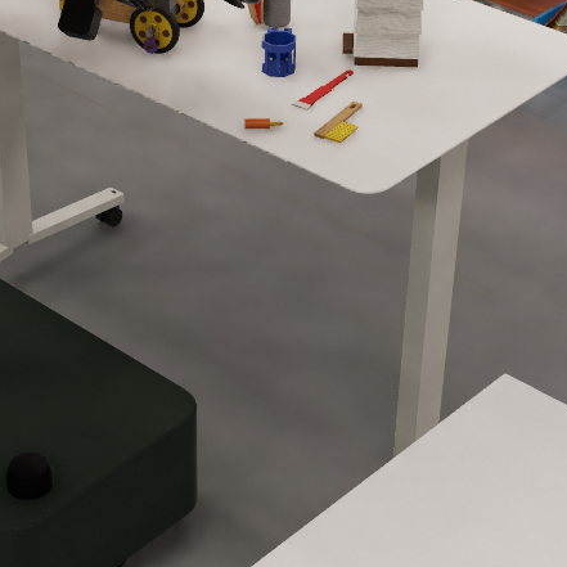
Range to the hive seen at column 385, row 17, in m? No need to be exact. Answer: That's 2.4 m.
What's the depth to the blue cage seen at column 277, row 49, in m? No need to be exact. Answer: Approximately 2.4 m.
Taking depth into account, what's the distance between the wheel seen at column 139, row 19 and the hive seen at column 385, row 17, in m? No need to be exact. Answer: Straight line: 0.4 m.
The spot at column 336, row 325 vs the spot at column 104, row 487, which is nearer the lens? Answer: It's the spot at column 104, row 487.
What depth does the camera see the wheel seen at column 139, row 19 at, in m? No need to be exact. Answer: About 2.4 m.
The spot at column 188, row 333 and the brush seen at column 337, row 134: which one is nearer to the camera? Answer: The brush seen at column 337, row 134, by the look of it.
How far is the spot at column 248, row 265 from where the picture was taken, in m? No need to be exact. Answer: 3.4 m.
